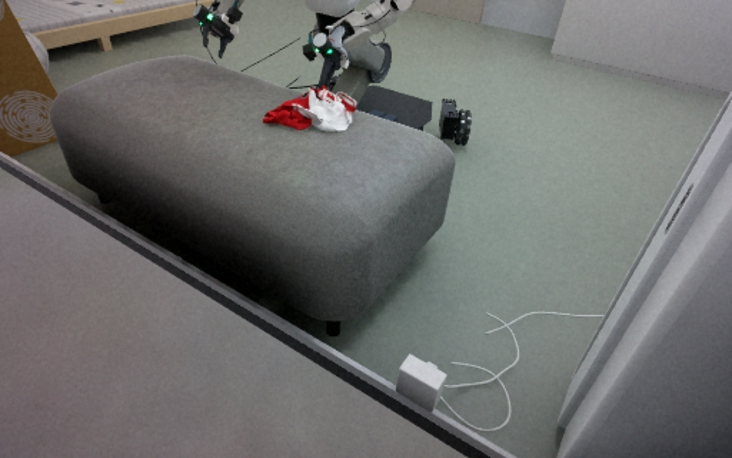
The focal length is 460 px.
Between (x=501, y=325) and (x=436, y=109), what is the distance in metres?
1.38

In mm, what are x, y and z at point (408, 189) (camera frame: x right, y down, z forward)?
(95, -89, 1040)

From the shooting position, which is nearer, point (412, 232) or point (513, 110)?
point (412, 232)

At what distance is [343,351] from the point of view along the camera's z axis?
1115 mm

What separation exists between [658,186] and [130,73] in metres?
1.94

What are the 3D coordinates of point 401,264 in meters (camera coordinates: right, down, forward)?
(0.088, 0.088, 1.160)

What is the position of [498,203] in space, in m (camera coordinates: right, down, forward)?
(0.477, -0.090, 1.662)

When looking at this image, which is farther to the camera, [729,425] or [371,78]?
[371,78]

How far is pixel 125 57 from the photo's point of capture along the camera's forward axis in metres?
2.62

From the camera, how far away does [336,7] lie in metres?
1.36

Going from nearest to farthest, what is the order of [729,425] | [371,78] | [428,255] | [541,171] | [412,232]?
[729,425] → [412,232] → [428,255] → [371,78] → [541,171]

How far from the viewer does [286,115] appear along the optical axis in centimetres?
115.1

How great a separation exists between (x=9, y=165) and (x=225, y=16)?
954mm

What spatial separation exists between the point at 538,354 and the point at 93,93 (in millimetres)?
1389

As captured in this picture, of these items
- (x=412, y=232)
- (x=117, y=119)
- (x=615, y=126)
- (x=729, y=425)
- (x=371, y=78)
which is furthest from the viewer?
(x=615, y=126)

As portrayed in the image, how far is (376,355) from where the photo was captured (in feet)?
3.65

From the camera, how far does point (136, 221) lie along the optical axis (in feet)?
4.80

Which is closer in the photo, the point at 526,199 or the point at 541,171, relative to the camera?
the point at 526,199

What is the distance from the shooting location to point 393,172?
104.3 centimetres

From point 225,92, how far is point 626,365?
1.17 metres

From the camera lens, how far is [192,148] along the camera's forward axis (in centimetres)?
111.4

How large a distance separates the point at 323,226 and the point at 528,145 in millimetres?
1424

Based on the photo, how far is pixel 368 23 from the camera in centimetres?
122.4
